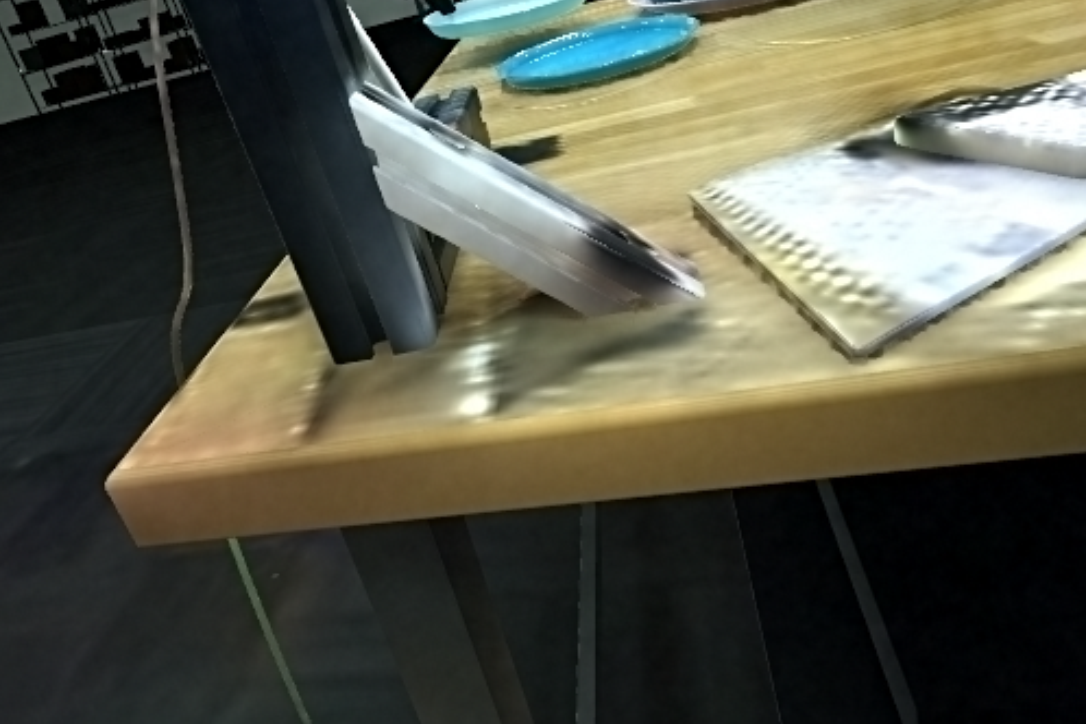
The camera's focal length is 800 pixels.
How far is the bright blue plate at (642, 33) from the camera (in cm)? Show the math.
Real span ≈ 16.9 cm
Edges: (501, 77), (695, 29)
Span in the image = √((695 - 501)² + (77 - 29)²) = 200 px
Distance = focal length × real span / span in the image = 800 × 16.9 / 200 = 67.6 cm
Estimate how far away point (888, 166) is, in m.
0.339
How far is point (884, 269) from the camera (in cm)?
26.8
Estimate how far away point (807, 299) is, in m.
0.261
